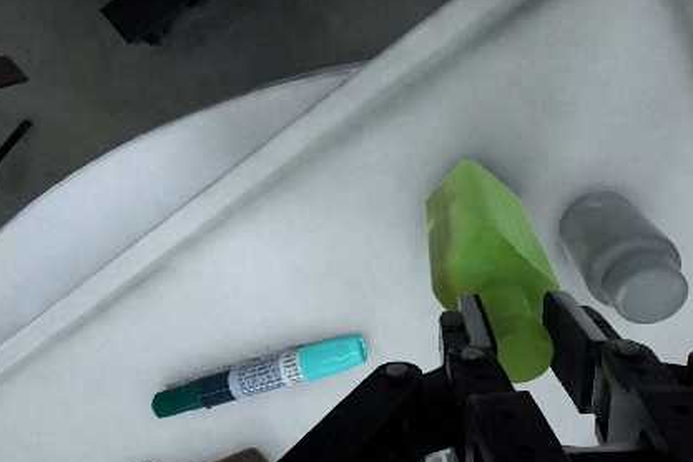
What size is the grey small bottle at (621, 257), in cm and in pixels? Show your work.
Physical span ≈ 7.6 cm
Edge pixels: (570, 206), (676, 312)
Span in the image = √((676 - 570)² + (312 - 206)²) = 150 px
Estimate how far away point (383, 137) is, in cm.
25.0
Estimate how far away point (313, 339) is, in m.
0.307
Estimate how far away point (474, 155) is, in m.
0.255
